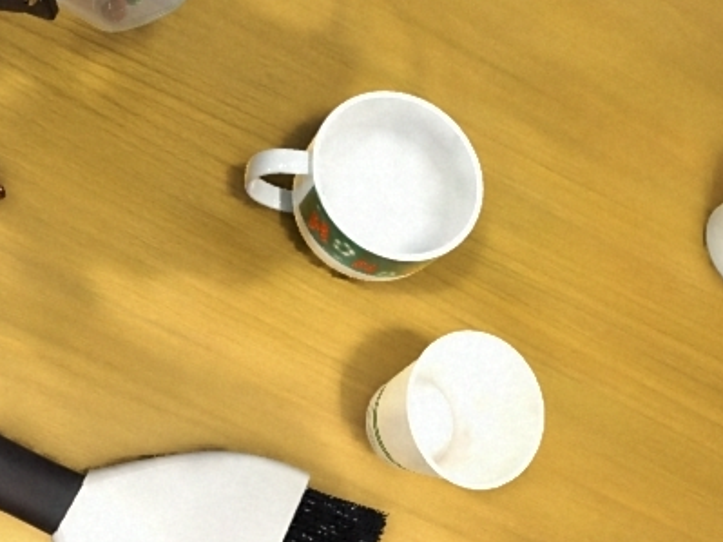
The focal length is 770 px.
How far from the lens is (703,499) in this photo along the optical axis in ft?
2.02

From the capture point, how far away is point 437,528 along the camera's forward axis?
0.54 m

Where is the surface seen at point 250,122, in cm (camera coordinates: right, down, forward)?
(-8.3, -11.4, 57.4)

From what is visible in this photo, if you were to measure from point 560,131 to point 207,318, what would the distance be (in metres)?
0.35

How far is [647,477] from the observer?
0.60m

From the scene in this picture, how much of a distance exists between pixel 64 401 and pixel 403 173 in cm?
28.2

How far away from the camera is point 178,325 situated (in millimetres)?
520

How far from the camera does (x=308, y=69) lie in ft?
1.98

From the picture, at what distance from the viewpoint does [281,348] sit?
0.54m

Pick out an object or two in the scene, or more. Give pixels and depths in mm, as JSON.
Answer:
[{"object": "mug", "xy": [375, 185], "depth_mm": 586}, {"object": "brush", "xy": [221, 535], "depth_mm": 474}, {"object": "white paper cup", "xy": [448, 414], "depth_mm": 558}]

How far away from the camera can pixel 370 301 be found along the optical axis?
1.865 ft

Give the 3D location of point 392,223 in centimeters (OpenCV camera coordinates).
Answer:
(2.4, -3.8, 58.2)

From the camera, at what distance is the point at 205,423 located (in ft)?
1.67

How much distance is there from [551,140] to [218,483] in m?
0.39
